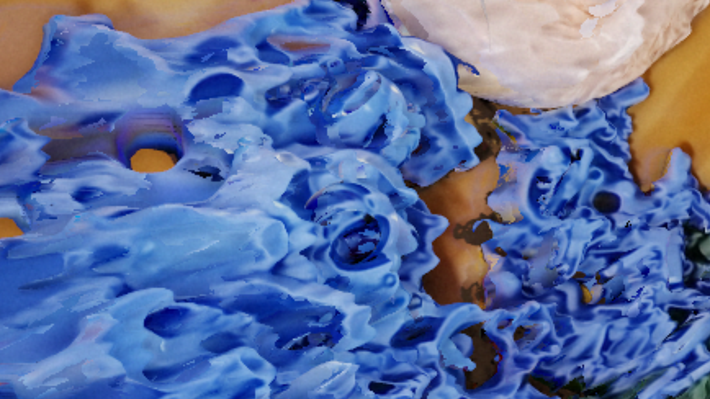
Work out how far the spot at (589, 62) is from the camera's viewpoint. Measure in m. Answer in a sentence. The image puts the spot at (589, 62) at a depth of 1.65 m.
I need to know if the spot at (285, 218) is closer than 2.5 m to the camera. yep
Give an estimate of the distance between the spot at (134, 372) and the spot at (285, 218). Measure in m. Answer in a sentence. The 3D distance between the spot at (134, 372) and the spot at (285, 218) comes to 0.13 m.
How far away does the spot at (596, 385) sit from the point where this was shot, in m? Answer in a sentence. The spot at (596, 385) has a depth from the camera of 1.62 m.
Depth to the spot at (398, 282), please. Measure in m. Answer in a sentence. The distance from the camera to the spot at (398, 282) is 1.57 m.
Now find how far the spot at (398, 282) is from the spot at (596, 385). Measure in m. Answer in a sentence. A straight line from the spot at (596, 385) to the spot at (398, 282) would be 0.15 m long.
is the camera less than 0.8 m away from the spot at (476, 84) nope
